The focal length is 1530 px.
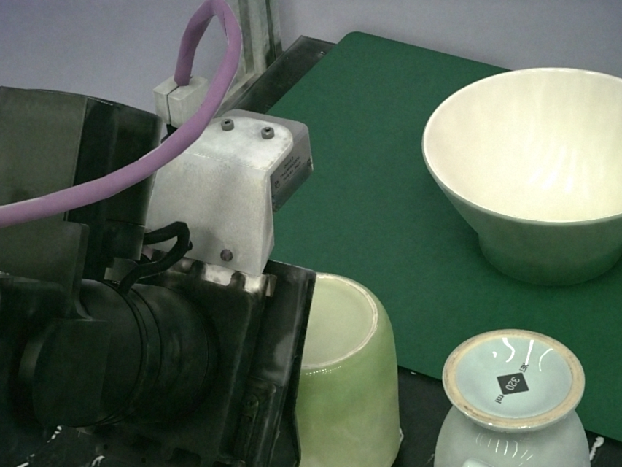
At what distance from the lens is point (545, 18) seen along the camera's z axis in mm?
1065

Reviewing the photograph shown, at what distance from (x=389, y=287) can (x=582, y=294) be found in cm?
11.4

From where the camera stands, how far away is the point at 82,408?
0.516 m

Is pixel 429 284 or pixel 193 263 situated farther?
pixel 429 284

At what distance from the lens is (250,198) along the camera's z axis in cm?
62.6

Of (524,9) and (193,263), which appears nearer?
(193,263)

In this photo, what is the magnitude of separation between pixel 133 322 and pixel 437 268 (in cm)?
37.6

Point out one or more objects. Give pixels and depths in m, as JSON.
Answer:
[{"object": "white bowl", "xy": [549, 144], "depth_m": 0.962}]

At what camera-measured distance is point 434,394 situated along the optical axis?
0.849 metres

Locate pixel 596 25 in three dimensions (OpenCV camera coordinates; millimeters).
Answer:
(196, -142, 1049)

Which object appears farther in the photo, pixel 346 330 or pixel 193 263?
pixel 346 330

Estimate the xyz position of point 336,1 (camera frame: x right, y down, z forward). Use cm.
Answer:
(1.9, -17.3, 114.7)

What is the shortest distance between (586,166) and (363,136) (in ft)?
0.532

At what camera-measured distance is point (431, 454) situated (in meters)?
0.815

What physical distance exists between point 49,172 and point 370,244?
1.427 ft

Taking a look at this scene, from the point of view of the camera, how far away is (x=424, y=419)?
32.88 inches

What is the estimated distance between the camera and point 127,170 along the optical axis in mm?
514

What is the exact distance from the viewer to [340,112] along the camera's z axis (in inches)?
41.88
